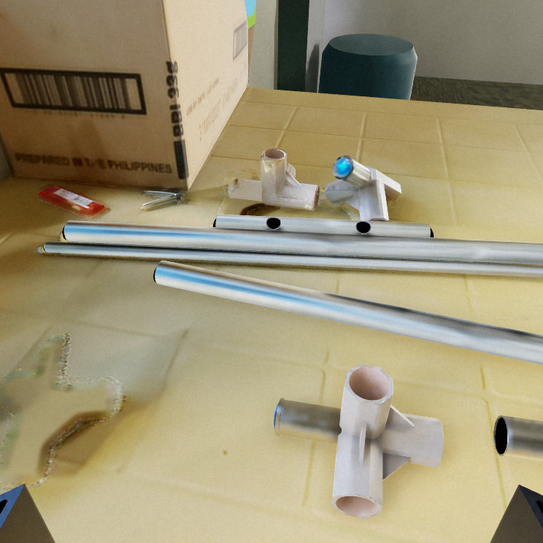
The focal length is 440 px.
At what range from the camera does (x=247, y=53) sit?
730mm

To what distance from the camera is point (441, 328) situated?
0.319 m

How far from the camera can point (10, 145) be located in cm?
49.5

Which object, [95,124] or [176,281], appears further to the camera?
[95,124]

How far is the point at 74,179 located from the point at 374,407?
0.437 metres

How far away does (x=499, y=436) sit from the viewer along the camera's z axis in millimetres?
251

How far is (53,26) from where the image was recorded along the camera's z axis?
404 mm

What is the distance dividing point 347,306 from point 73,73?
347 millimetres

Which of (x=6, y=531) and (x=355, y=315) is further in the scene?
(x=355, y=315)

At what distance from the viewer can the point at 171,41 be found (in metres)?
0.402

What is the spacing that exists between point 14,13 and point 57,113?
9.2cm

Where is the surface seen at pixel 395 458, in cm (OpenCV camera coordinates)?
(7.0, 10.6, 24.8)

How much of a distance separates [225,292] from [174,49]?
0.237m

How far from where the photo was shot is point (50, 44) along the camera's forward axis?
0.414 meters

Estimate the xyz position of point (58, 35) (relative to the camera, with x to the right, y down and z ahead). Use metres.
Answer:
(-0.197, -0.219, 0.408)

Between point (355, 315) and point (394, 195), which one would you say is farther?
point (394, 195)

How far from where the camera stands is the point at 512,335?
311 mm
